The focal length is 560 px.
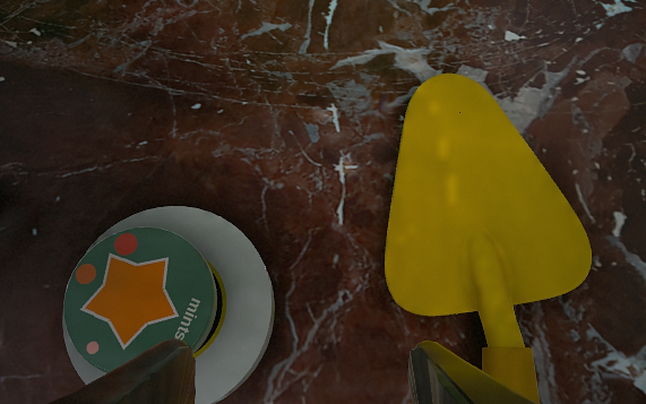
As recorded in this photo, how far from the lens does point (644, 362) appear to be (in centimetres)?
20.4

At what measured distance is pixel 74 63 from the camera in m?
0.24

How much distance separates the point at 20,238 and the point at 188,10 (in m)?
0.12

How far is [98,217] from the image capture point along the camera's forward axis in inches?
8.58

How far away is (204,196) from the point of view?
0.725 ft

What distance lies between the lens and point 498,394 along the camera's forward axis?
6.7cm

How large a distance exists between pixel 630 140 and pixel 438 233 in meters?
0.09

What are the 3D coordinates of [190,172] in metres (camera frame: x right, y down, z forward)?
(-0.053, -0.012, 0.224)

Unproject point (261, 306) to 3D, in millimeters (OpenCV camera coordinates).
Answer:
(-21, 36, 193)

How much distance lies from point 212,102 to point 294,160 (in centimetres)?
4.3

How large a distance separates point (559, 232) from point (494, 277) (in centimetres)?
2.9

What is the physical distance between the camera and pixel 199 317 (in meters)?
0.18

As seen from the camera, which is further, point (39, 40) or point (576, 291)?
point (39, 40)

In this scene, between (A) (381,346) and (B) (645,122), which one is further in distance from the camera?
(B) (645,122)

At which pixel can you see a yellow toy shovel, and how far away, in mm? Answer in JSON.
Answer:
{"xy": [456, 178], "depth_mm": 216}

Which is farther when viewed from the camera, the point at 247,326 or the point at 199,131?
the point at 199,131

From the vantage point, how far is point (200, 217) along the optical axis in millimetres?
203

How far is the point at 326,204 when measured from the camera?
0.22 m
